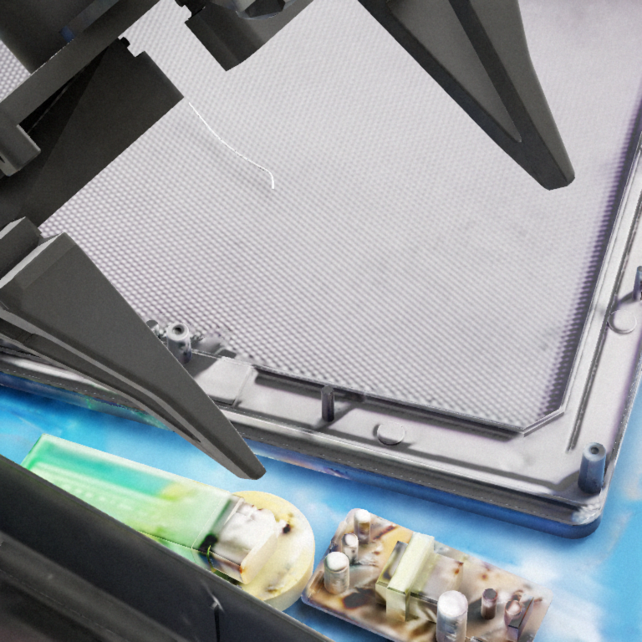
the camera and the small brown circuit board seen at 420,586 more than 0.28m apart?
=> yes
The surface at 352,552 is how far from the small brown circuit board seen at 420,586?
=> roughly 0.025m
depth of the surface at 103,390
=> Maybe 0.724m.
What's the camera depth reading for the surface at 270,380?
=> Around 0.725m.
What distance is there between the surface at 300,119 and the surface at 365,206?
=> About 0.044m apart.
From the surface at 270,380, how far is the surface at 612,558?
=> approx 0.119m
